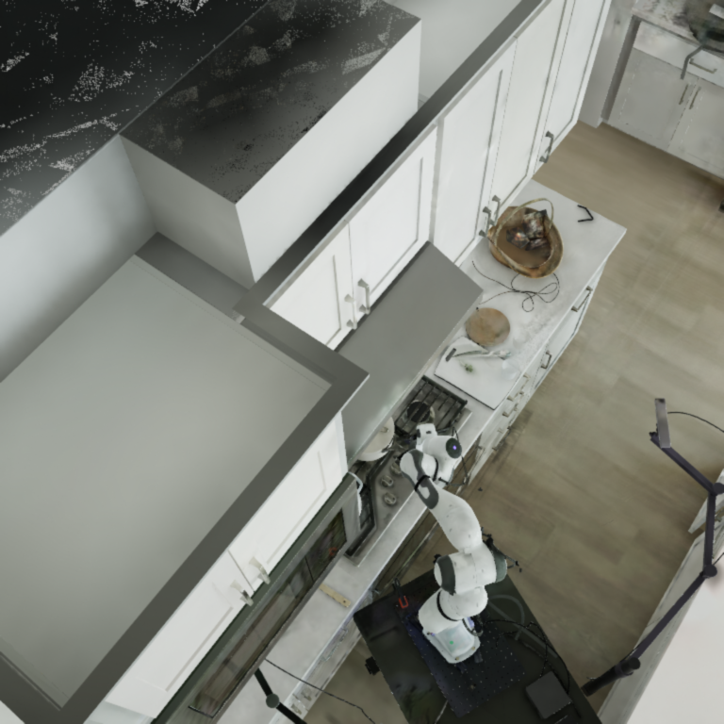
### Which is nearer to the camera, would you say: the spot at [331, 304] or the hob grate located at [456, 414]?
A: the hob grate located at [456, 414]
B: the spot at [331, 304]
B

### Checking: how far is the round wooden board located at [494, 329] from my camera right now?
A: 200 cm
B: 116 cm
C: 590 cm
D: 343 cm
D

### In this picture, how far from the camera is the spot at [165, 682]?
A: 88 cm
B: 124 cm
C: 174 cm
C

### Please determine how far apart the spot at [81, 304] and the white cutting board located at [495, 388] are.
A: 190 cm
B: 113 cm
C: 68 cm
A

### How far is the round wooden board located at [494, 329] to the spot at [281, 222]?
A: 385 cm
B: 1634 cm
C: 793 cm
D: 187 cm
D

### In this picture, how far from the camera is the spot at [150, 552]?
A: 154 cm
B: 93 cm
A

### What distance separates the white cutting board located at [495, 388] from the camera?
A: 561 cm
B: 330 cm
B

### Between the spot at [361, 419] and the spot at [281, 222], which is at greater depth?
A: the spot at [281, 222]
B: the spot at [361, 419]
B

